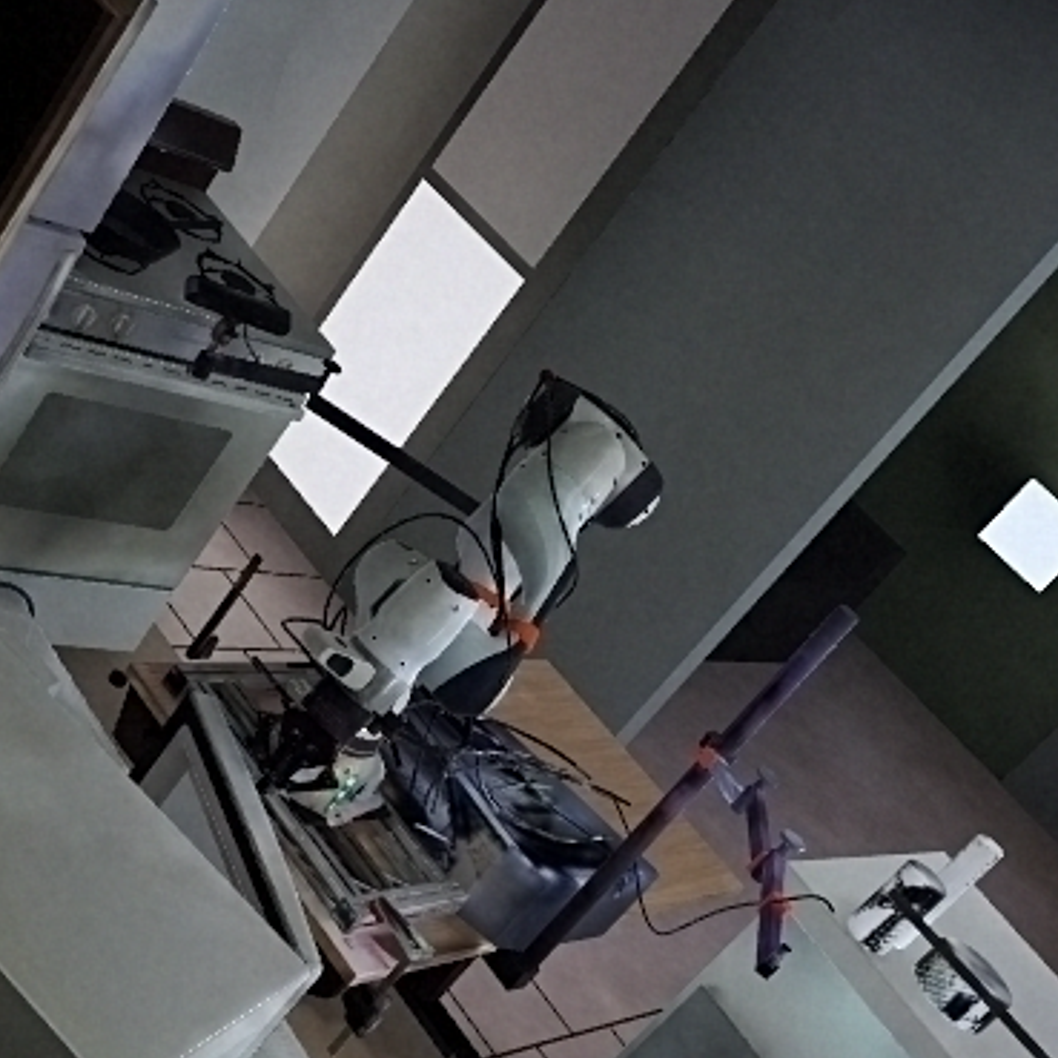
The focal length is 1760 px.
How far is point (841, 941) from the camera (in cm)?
291.2
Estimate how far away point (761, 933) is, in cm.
202.3
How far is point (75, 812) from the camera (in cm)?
178.1
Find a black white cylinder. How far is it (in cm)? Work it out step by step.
Position in the image: (873, 927)
Endpoints: (860, 942), (934, 872)
Span in the image = √((934 - 860)² + (942 - 872)²) = 102 px
Actual span ≈ 16.6 cm
Distance = focal length · actual span / span in the image = 1760 · 16.6 / 102 = 286.4 cm
